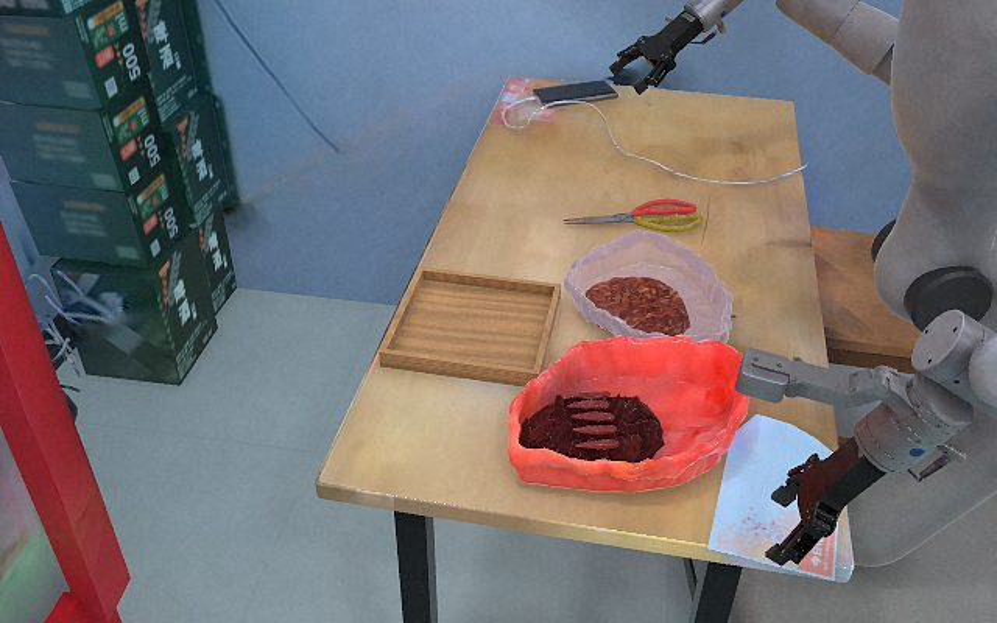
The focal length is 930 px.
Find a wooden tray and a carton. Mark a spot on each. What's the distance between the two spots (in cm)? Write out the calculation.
Wooden tray: pixel (465, 279), depth ~ 134.9 cm
Carton: pixel (128, 315), depth ~ 217.9 cm
Offset across the image ~ 82.0 cm
Depth offset = 217.9 - 134.9 = 83.0 cm
Distance = sqrt(offset across the image**2 + depth offset**2) = sqrt(82.0**2 + 83.0**2) = 116.7 cm
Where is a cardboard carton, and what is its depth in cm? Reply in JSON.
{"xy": [111, 226], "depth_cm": 207.9}
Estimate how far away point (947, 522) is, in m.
1.43
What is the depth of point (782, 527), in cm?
101.2
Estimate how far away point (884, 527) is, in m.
1.43
